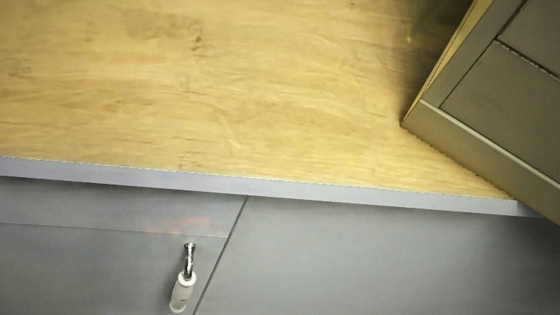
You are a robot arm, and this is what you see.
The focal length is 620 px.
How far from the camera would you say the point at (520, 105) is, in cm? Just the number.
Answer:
44.7
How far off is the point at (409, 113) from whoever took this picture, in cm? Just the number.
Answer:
50.8
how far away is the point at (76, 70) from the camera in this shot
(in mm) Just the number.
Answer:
472
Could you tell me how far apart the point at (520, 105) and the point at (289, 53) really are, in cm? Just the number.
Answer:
19.5
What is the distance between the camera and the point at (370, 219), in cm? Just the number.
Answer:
59.0
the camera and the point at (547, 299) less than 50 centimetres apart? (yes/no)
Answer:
no
